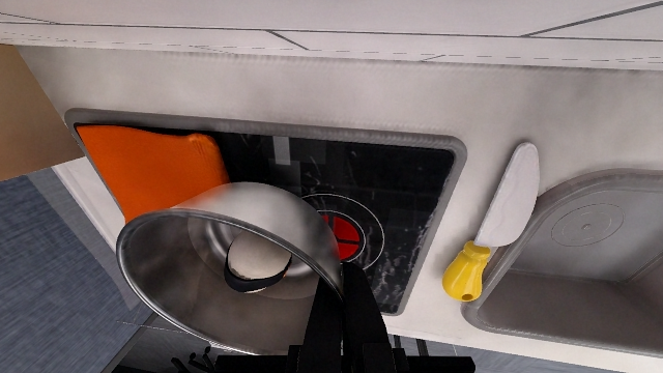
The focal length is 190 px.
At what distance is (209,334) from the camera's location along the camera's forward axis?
12.8 cm

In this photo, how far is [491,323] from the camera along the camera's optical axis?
7.67 inches

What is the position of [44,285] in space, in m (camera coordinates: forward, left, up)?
(0.224, 0.333, -0.115)

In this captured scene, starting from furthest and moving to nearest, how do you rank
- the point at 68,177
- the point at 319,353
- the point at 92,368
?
the point at 92,368 > the point at 68,177 > the point at 319,353

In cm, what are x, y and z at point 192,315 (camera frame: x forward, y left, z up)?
(12.8, 9.2, -8.5)

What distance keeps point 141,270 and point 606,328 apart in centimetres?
40.1

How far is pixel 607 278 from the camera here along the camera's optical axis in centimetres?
23.1

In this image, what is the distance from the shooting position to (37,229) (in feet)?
0.708

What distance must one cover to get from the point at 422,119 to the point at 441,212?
0.221 feet

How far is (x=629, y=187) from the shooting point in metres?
0.111

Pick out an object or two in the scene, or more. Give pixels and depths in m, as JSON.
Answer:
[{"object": "toy knife", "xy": [506, 219], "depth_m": 0.131}]

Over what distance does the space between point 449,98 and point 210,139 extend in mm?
144

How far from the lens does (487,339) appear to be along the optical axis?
214 millimetres

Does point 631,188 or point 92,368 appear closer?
point 631,188

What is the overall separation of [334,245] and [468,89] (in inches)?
4.34

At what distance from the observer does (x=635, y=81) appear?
0.093 metres

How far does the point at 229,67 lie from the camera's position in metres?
0.112

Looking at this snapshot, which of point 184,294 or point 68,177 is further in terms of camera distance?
point 68,177
